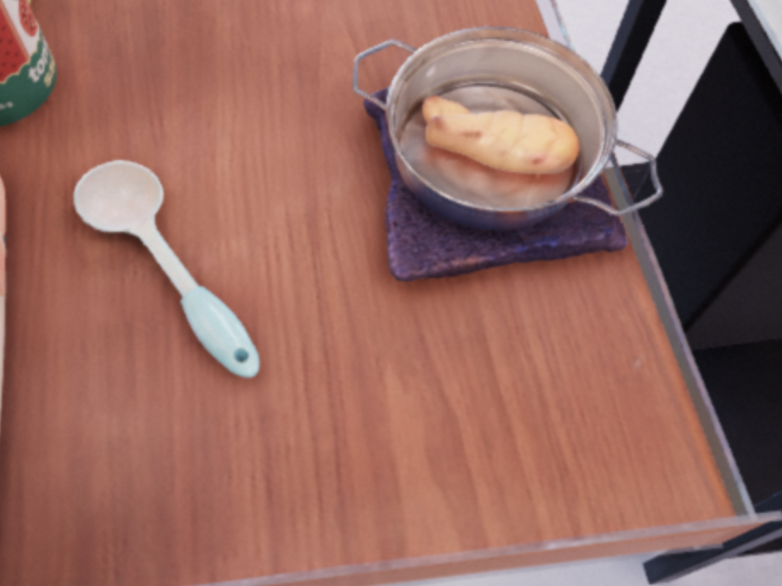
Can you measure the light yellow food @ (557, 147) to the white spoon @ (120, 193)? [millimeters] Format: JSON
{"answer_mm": 209}
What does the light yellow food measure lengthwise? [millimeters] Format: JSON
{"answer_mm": 67}
